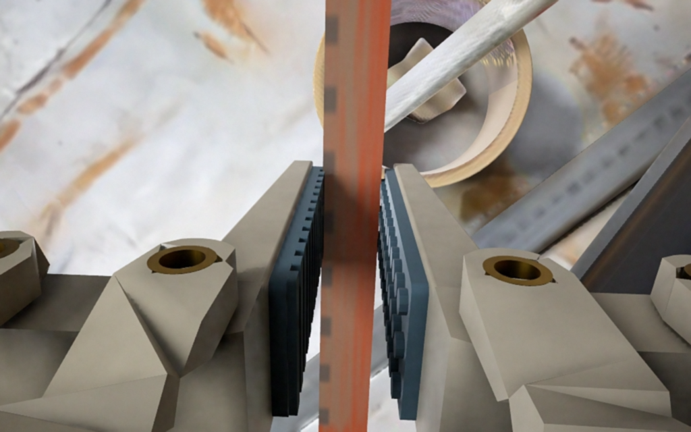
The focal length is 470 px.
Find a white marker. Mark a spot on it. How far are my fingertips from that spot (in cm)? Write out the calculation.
Where the fingertips would meet: at (351, 210), depth ≈ 10.3 cm
White marker: at (413, 93), depth ≈ 20.2 cm
Ahead = object depth − fingertip depth = 20.2 − 10.3 = 9.9 cm
Right of the fingertips ≈ 2.8 cm
Down from the fingertips ≈ -5.1 cm
Distance = √(ahead² + right² + down²) = √(9.9² + 2.8² + (-5.1)²) = 11.5 cm
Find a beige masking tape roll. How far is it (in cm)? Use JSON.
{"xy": [510, 89], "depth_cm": 19.5}
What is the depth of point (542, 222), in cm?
23.5
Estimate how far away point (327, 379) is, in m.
0.12
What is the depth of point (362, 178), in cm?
9.9
